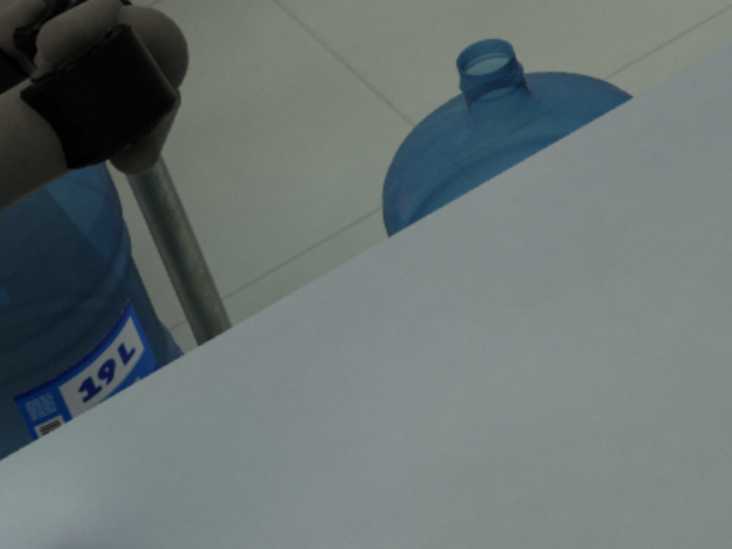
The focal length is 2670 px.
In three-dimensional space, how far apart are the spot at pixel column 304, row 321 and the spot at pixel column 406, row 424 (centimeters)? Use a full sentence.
distance from the spot at pixel column 304, row 321 to the spot at pixel column 406, row 424 is roughly 12 cm
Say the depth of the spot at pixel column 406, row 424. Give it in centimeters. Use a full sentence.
The spot at pixel column 406, row 424 appears at a camera distance of 143 cm.
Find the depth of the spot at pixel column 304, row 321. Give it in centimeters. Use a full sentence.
The photo places the spot at pixel column 304, row 321 at a depth of 152 cm.
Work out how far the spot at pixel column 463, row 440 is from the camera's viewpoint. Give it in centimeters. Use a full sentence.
The camera sees the spot at pixel column 463, row 440 at a depth of 141 cm.
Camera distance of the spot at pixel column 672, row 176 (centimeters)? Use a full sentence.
As far as I can tell, the spot at pixel column 672, row 176 is 152 cm from the camera.
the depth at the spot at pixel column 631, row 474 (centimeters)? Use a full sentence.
From the viewpoint of this photo, the spot at pixel column 631, row 474 is 136 cm away.
